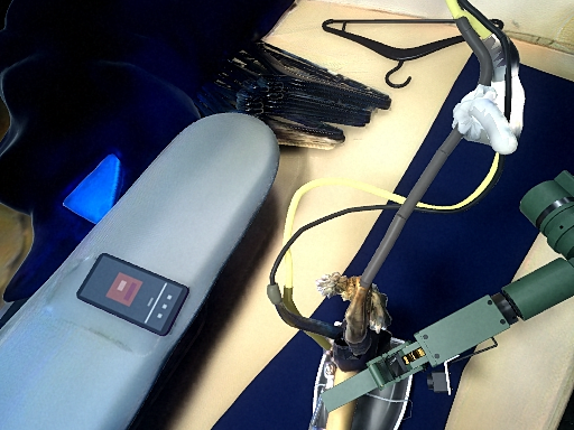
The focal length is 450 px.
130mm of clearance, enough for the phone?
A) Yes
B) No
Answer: A
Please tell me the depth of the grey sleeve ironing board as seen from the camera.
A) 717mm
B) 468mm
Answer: A
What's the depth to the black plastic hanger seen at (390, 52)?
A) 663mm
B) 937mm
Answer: B
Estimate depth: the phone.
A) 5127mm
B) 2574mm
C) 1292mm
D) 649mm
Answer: D
